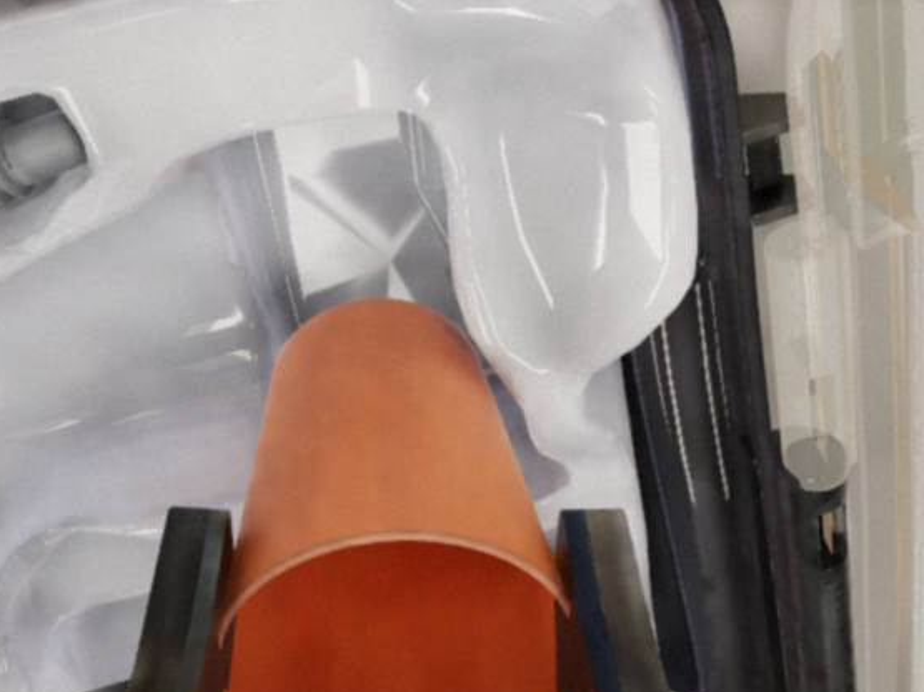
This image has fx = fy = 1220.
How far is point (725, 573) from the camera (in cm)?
21.5
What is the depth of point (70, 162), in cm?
14.8
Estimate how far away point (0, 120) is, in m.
0.15
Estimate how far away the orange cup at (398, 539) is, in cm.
13.5
